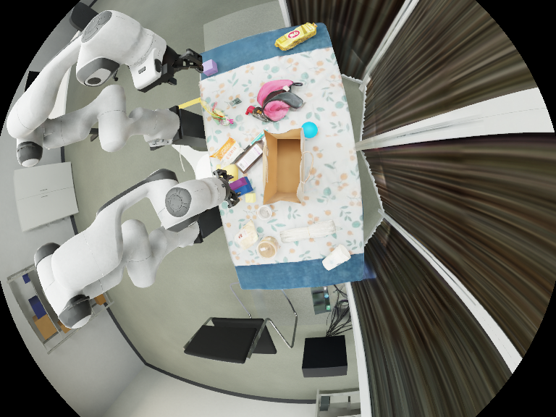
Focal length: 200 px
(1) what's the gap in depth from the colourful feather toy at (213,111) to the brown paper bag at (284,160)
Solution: Around 5.7 inches
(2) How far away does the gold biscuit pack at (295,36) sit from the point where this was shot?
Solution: Around 22.8 inches
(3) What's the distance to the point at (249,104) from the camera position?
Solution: Around 28.5 inches
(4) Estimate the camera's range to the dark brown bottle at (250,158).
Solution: Around 28.9 inches
